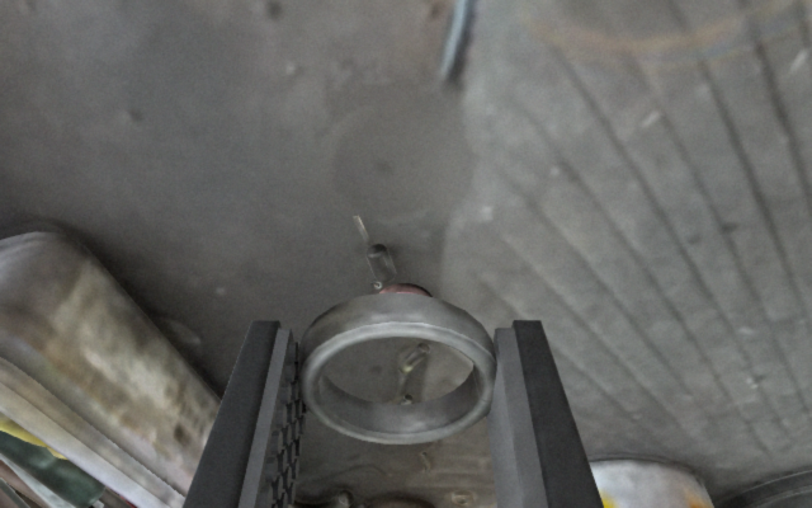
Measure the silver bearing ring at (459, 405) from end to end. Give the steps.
Physical size ~ 3.1 cm
Edges: (298, 368), (497, 368)
Size in pixels = 497 - 298 = 199 px
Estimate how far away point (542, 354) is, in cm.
8.7
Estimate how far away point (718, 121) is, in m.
0.145
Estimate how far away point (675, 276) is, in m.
0.179
